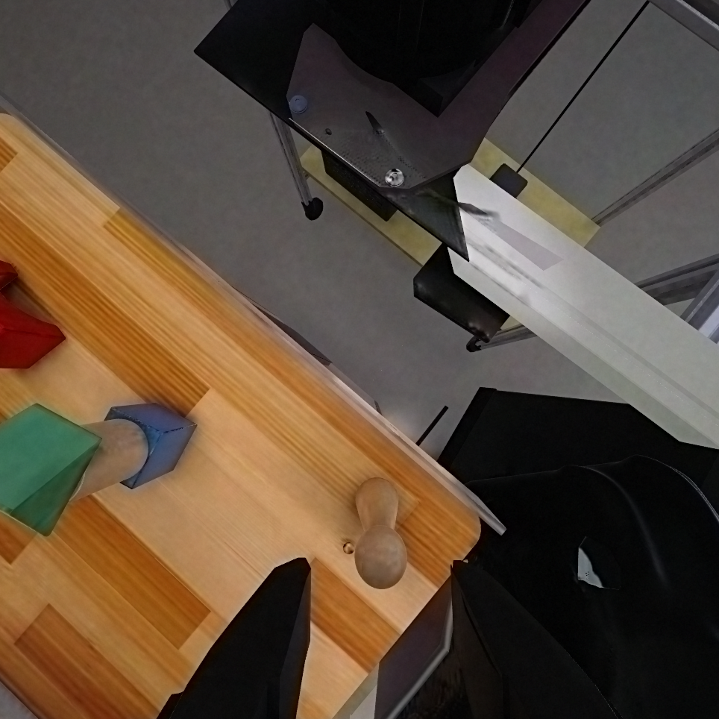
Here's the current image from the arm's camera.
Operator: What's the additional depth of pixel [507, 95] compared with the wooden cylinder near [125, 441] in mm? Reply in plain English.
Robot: In this image, pixel [507, 95] is behind the wooden cylinder near [125, 441] by roughly 22 millimetres.
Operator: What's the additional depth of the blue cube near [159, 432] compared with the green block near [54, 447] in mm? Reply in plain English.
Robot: In this image, the blue cube near [159, 432] is behind the green block near [54, 447] by roughly 38 millimetres.
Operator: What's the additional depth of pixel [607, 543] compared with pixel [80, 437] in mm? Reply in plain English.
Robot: In this image, pixel [607, 543] is behind pixel [80, 437] by roughly 96 millimetres.
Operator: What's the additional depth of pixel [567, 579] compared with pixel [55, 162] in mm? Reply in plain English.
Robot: In this image, pixel [567, 579] is behind pixel [55, 162] by roughly 32 millimetres.
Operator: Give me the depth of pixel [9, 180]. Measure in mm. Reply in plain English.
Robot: The range from the camera to pixel [9, 180] is 178 millimetres.
